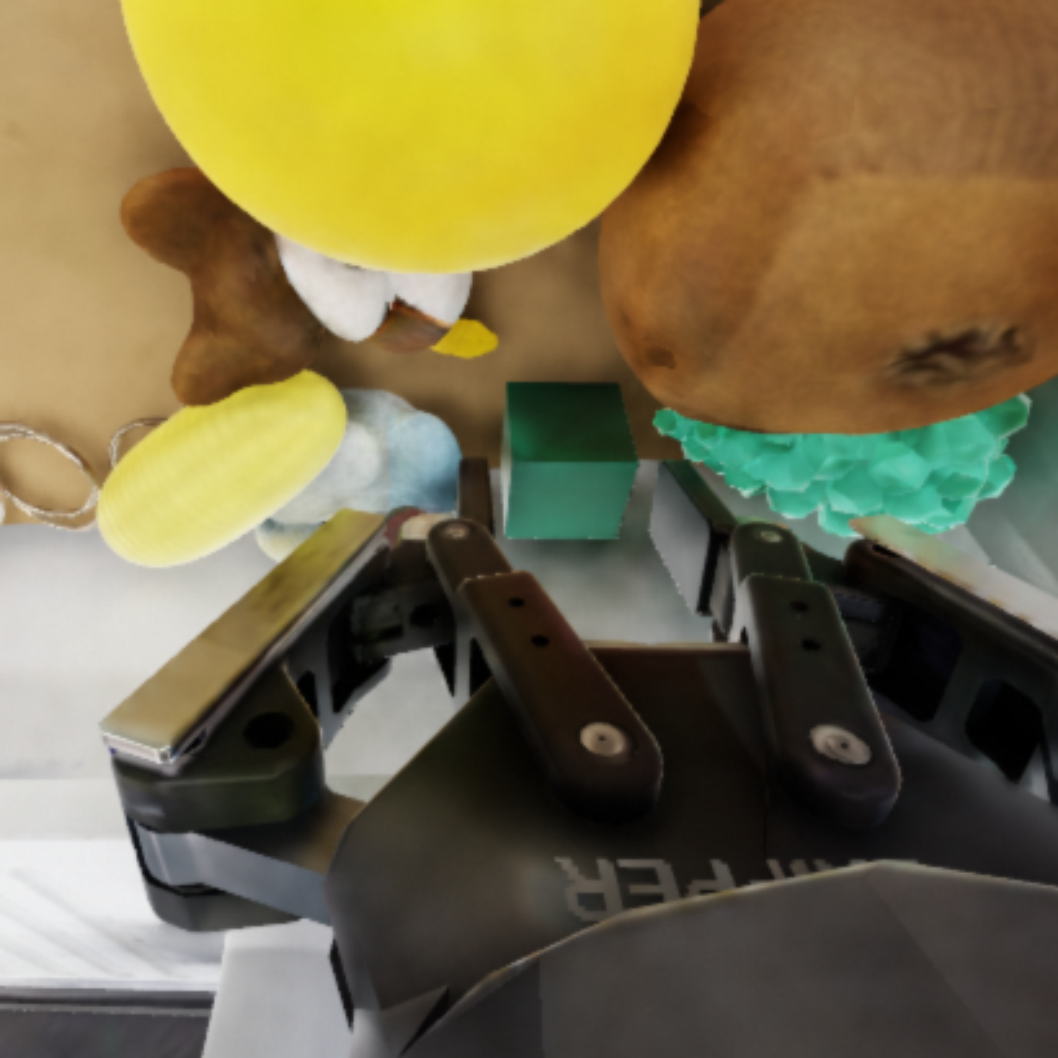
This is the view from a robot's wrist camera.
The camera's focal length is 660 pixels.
- Any idea how wide the green block toy near (x=581, y=465) is in inches?
- About 1.3in.
- the looped cord near (x=86, y=468) vs the yellow corn plush near (x=205, y=470), which is further away
- The looped cord.
- Depth estimate for the green block toy near (x=581, y=465), please. Use inches.
- About 6.0in.
